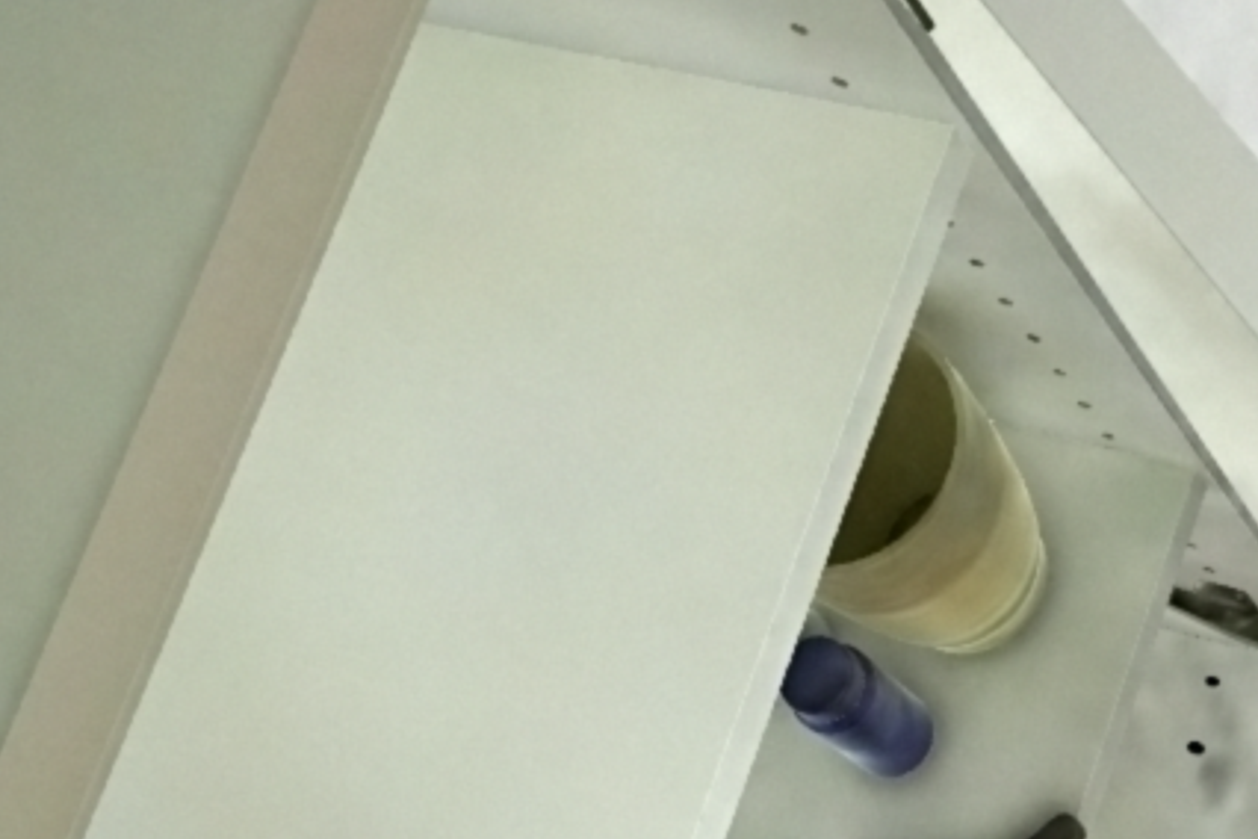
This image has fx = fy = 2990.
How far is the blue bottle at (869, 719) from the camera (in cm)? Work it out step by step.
Real span ≈ 3.2 cm
Edge pixels: (843, 753), (900, 683)
Apparent span = √((900 - 843)² + (753 - 683)²) = 90 px
Distance = focal length × real span / apparent span = 2990 × 3.2 / 90 = 106.3 cm
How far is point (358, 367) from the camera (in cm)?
88.2
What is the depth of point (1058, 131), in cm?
58.0
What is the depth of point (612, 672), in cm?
82.2
